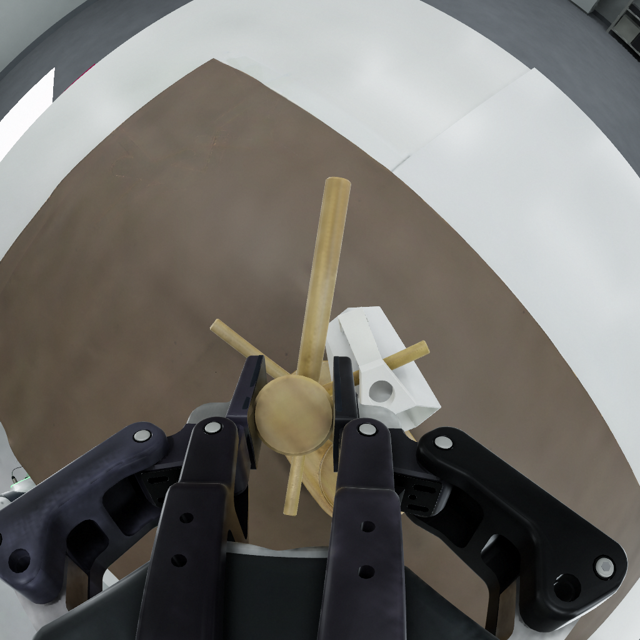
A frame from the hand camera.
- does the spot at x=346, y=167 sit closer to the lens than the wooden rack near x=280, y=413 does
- no
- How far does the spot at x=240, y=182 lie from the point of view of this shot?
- ~45.1 centimeters
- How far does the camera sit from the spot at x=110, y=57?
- ~52.0 centimeters
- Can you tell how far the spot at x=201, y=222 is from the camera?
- ~44.0 centimeters
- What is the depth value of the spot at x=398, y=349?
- ~26.0 centimeters
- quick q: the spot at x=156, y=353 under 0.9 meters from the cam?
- yes
